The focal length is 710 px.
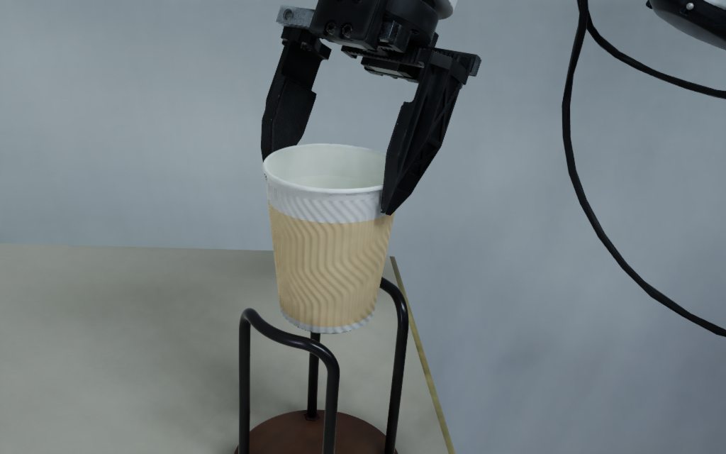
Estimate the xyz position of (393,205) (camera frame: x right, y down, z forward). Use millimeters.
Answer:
(14, -10, 343)

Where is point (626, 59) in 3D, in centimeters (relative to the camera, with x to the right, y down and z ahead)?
(17.1, -10.8, 46.4)

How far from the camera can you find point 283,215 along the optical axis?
0.350 meters

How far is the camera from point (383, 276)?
2.295 ft

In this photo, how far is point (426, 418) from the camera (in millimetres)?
504

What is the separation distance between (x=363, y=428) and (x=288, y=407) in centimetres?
6.1

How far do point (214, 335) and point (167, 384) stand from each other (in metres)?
0.072

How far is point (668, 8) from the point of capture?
38.6cm

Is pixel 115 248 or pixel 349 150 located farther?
pixel 115 248

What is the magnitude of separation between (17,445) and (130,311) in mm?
170

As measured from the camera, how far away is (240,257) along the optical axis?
28.14 inches

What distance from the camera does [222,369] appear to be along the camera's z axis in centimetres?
53.9

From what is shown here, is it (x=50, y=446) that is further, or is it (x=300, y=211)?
(x=50, y=446)

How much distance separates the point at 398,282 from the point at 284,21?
364mm

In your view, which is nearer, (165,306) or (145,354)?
(145,354)

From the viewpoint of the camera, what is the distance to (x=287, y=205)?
34.5 cm

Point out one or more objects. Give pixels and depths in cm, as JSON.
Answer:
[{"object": "black wire cup holder", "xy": [280, 440], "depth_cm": 45.8}]

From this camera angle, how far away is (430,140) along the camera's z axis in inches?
13.16
